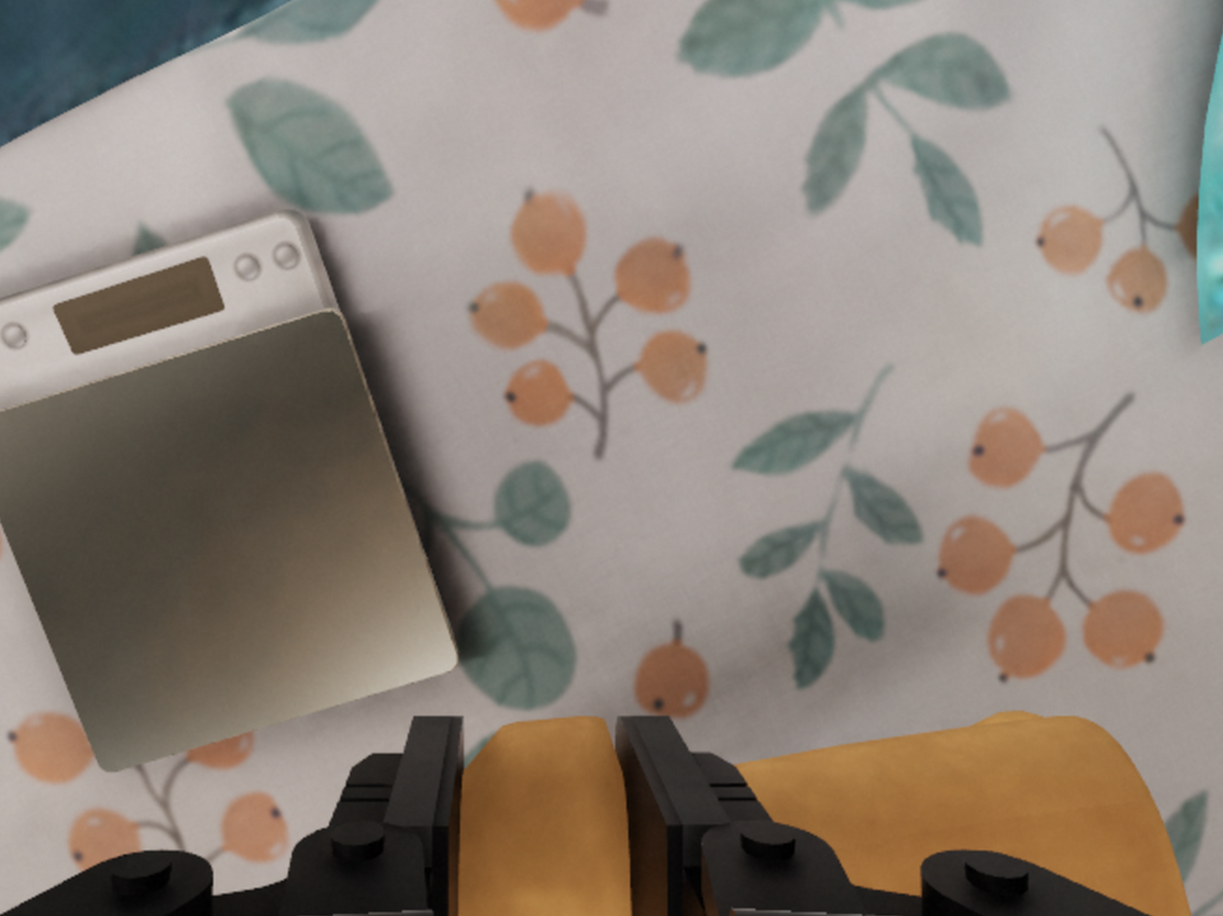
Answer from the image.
Q1. the kitchen scale at <116, 399> how wide
Report lengths in cm.
A1. 9.8

